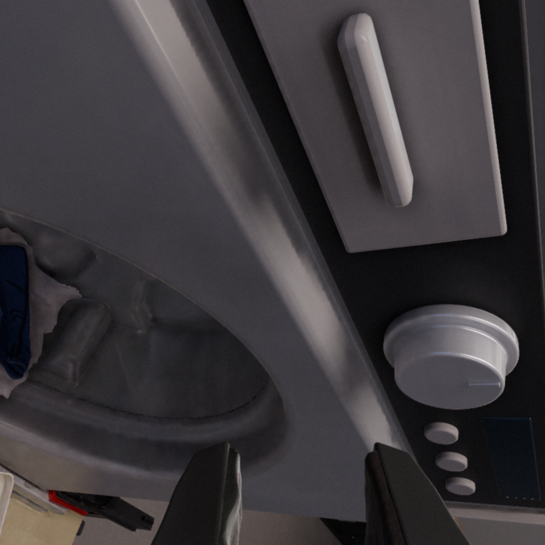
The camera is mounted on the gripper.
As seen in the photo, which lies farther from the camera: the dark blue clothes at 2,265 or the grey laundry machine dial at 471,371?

The dark blue clothes

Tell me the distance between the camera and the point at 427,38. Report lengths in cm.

12.4 cm

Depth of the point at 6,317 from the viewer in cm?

38.6 cm

